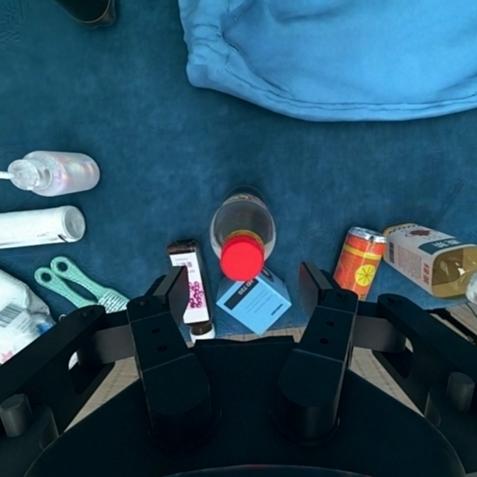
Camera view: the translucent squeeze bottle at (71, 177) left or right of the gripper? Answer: Left, no doubt.
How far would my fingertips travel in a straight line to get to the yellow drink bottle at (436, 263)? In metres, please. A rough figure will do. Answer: The fingertips are 0.27 m from the yellow drink bottle at (436, 263).
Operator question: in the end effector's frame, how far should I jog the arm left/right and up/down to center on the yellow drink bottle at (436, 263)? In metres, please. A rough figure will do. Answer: In the tool frame, pointing the fingers straight at the yellow drink bottle at (436, 263) calls for a shift of 0.22 m right and 0.05 m down.
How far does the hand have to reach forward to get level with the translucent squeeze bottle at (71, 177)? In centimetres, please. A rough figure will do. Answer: 20 cm more.
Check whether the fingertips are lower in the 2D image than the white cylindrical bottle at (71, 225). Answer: Yes.
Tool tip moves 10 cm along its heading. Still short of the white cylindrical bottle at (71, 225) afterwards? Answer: Yes.
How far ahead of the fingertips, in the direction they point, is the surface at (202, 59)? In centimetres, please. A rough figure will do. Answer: Roughly 22 cm.
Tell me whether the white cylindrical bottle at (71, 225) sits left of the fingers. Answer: Yes.
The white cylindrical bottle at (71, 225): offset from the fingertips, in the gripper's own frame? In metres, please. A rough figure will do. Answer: In the end effector's own frame, reaching the white cylindrical bottle at (71, 225) takes a move of 0.24 m left, 0.02 m down and 0.25 m forward.
